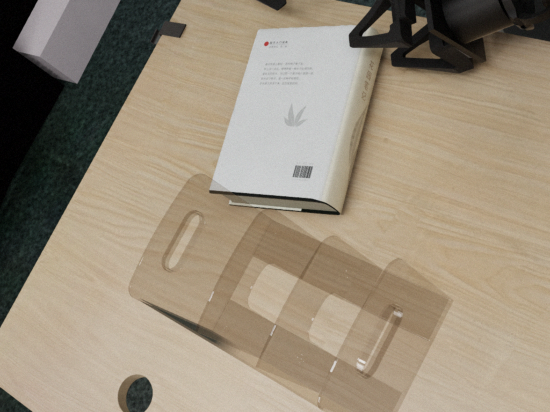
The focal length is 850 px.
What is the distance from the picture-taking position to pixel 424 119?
0.891m

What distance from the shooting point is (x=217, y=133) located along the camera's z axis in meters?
1.028

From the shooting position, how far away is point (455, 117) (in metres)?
0.873

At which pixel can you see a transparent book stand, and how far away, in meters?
[222,296], 0.787 meters

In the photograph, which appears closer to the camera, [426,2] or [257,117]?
[426,2]

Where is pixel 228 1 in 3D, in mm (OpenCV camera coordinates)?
(-62, -268, 1106)

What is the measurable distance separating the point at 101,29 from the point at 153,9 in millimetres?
161

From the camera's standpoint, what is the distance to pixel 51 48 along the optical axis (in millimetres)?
2124

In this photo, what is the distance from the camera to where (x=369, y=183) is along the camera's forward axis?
0.895m

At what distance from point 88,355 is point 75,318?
0.056 m

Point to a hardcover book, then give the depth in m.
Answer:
(297, 168), 0.898 m

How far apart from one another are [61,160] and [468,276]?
1525 mm

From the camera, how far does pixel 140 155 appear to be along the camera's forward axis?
1.079 m

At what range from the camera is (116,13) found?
2.243 m

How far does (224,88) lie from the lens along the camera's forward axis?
3.446 ft

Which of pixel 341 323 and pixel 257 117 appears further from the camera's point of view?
pixel 257 117

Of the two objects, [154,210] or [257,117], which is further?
[154,210]

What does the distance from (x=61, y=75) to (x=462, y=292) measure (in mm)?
1637

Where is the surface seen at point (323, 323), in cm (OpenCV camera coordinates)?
(4.9, 11.9, 85.9)
